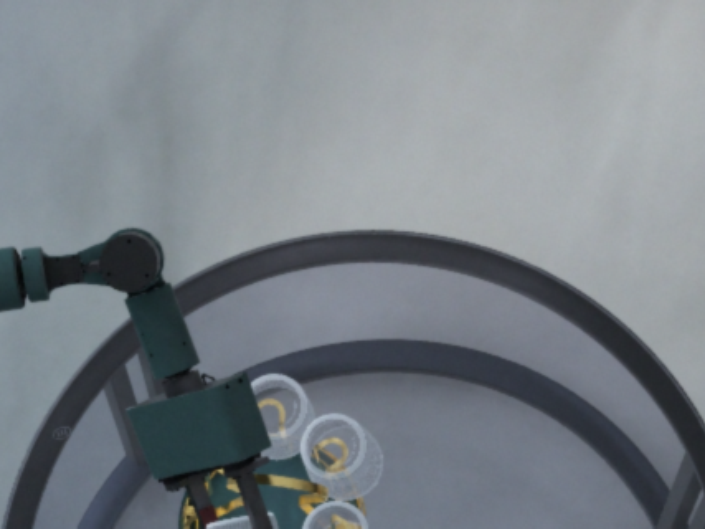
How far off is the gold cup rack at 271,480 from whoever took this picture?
2.79m
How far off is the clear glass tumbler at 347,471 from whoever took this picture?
2.84m
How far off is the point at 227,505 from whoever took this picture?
2.94m
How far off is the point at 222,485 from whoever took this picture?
3.01m
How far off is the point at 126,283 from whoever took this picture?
2.62m
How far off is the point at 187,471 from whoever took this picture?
2.71m
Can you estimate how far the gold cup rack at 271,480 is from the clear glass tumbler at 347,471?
0.09m
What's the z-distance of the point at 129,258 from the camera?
2.62m
